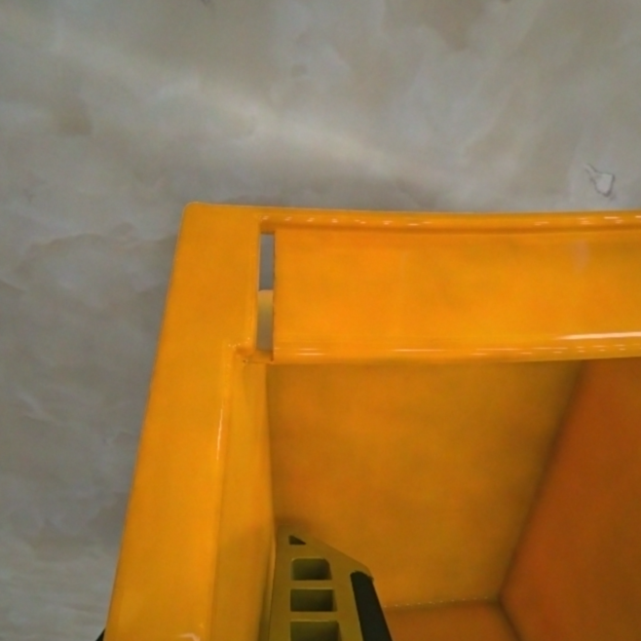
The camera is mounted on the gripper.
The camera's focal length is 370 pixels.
Q: What's the additional depth of point column 33, row 506 compared with point column 243, row 254?
Options: 1.1 inches | 2.4 inches | 5.2 inches | 11.4 inches
A: 5.2 inches
Q: What's the additional depth of point column 597, row 2 compared with point column 553, row 232?
Options: 1.9 inches | 0.9 inches
A: 1.9 inches
Q: How much distance separates the camera from point column 551, row 380?
Options: 4.7 inches | 3.1 inches
A: 4.7 inches
